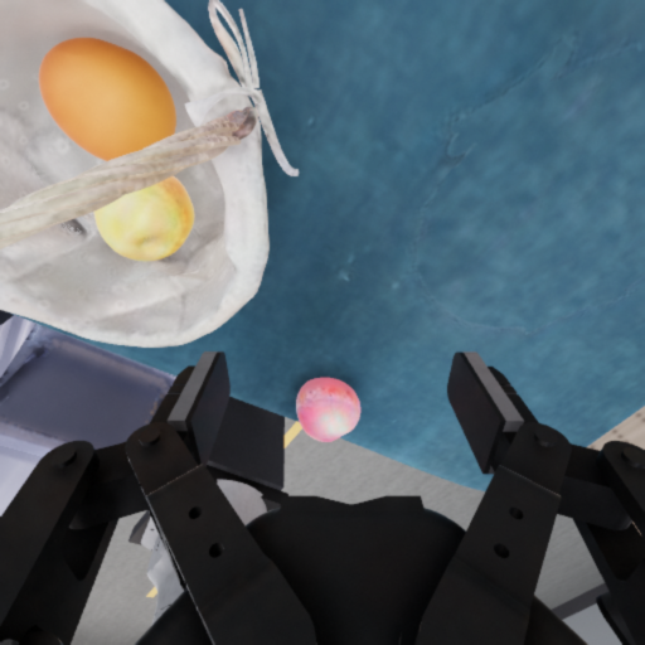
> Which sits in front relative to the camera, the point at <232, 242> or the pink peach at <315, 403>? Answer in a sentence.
I'd say the point at <232, 242>.
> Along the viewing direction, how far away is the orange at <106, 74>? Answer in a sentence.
The orange at <106, 74> sits about 0.205 m away.
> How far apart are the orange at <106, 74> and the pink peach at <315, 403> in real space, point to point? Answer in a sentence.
My estimate is 0.320 m.
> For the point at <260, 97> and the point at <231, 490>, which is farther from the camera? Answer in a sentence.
The point at <231, 490> is farther.
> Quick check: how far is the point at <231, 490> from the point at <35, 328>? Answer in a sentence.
It's about 0.391 m.
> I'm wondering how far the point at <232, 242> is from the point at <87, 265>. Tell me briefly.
Around 0.133 m, point to point.
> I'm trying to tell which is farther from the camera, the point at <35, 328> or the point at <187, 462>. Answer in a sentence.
The point at <35, 328> is deeper.
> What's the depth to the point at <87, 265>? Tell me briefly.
Approximately 0.277 m.
